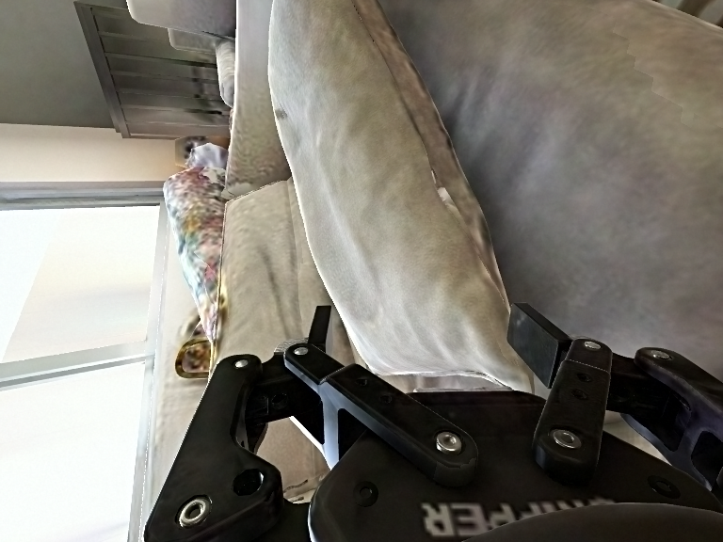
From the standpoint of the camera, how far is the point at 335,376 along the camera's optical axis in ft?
0.29

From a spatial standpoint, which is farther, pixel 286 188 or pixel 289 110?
pixel 286 188

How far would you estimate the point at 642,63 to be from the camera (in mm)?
212

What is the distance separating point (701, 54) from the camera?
0.20m

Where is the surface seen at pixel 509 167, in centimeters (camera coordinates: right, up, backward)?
(12.7, 8.9, -27.9)

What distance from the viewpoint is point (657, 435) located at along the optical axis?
104 mm

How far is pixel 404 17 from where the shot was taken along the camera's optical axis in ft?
1.30

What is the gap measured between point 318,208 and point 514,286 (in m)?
0.23

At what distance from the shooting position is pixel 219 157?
148.0 cm

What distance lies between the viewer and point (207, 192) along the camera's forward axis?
103.0 centimetres

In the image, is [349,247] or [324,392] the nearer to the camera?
[324,392]

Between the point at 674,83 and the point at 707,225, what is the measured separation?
9.0cm

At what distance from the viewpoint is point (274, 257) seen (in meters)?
0.80

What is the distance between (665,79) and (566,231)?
10.4cm

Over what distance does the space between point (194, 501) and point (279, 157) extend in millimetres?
1059

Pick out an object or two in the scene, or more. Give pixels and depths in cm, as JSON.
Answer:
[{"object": "pillow", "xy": [343, 72], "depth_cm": 32.0}]

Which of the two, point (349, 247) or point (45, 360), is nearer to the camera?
point (349, 247)

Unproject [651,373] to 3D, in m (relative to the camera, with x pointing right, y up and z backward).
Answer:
(0.092, -0.032, -0.104)
